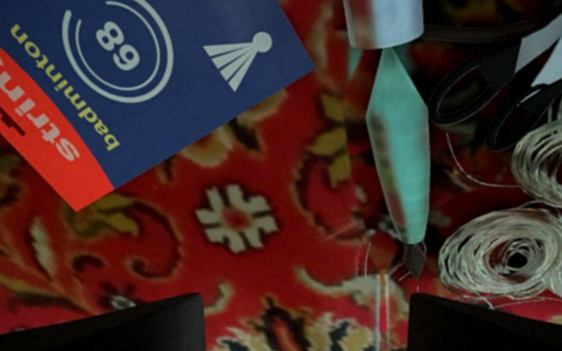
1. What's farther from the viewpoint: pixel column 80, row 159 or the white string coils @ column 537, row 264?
pixel column 80, row 159
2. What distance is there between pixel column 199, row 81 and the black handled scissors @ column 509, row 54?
145 mm
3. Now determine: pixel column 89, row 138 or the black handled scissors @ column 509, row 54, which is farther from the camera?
pixel column 89, row 138
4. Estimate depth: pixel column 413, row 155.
212 mm
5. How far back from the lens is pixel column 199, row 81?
241 mm
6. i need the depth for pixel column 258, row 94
240 mm
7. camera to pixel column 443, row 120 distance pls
220 mm
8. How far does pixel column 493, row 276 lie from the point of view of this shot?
243 mm
